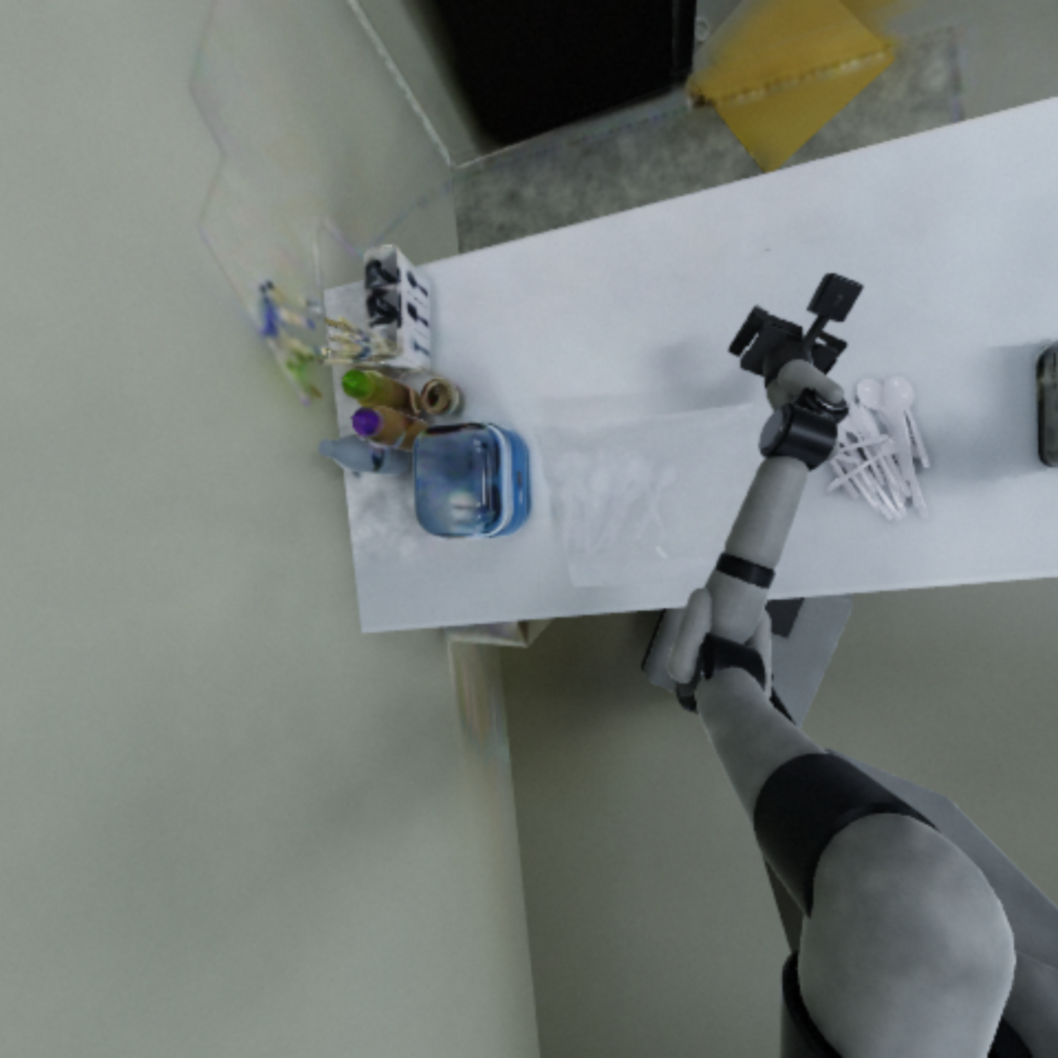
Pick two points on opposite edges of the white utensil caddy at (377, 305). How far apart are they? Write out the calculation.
Actual size ≈ 20.3 cm
Opposite edges: (373, 361), (383, 244)
Apparent size = √((383 - 373)² + (361 - 244)²) = 117 px
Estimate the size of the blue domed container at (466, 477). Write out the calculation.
Actual size ≈ 18.3 cm
Opposite edges: (459, 423), (459, 537)
Apparent size = 537 - 423 = 114 px
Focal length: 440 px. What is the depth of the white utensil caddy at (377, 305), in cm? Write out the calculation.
Depth = focal length · actual size / apparent size = 440 · 20.3 / 117 = 76.3 cm
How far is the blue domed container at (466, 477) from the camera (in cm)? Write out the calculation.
Depth = focal length · actual size / apparent size = 440 · 18.3 / 114 = 70.6 cm
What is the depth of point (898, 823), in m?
0.23
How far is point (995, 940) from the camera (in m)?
0.19
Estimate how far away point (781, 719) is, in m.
0.36
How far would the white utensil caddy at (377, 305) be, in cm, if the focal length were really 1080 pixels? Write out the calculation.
Depth = focal length · actual size / apparent size = 1080 · 20.3 / 117 = 187.4 cm
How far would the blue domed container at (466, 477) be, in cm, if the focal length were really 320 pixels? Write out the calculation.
Depth = focal length · actual size / apparent size = 320 · 18.3 / 114 = 51.4 cm
